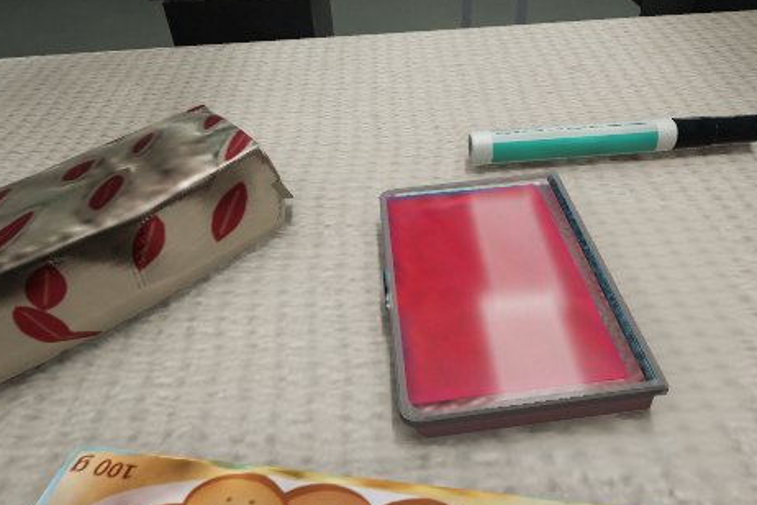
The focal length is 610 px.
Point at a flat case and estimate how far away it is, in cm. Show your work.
Pixel: (484, 269)
Opposite edges: (390, 316), (617, 287)
Span in pixels = √((617 - 390)² + (316 - 287)²) = 229 px
Actual span ≈ 8.0 cm
Distance = focal length × actual span / span in pixels = 610 × 8.0 / 229 = 21.3 cm
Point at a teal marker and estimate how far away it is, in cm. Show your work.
Pixel: (643, 130)
Opposite edges: (468, 148), (676, 133)
Span in pixels = √((676 - 468)² + (148 - 133)²) = 209 px
Actual span ≈ 10.3 cm
Distance = focal length × actual span / span in pixels = 610 × 10.3 / 209 = 30.1 cm
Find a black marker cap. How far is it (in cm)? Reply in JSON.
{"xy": [720, 127], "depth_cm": 30.3}
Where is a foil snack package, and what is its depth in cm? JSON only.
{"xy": [158, 204], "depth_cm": 22.8}
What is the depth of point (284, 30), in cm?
59.2
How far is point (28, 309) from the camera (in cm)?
20.5
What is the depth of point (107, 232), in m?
0.217
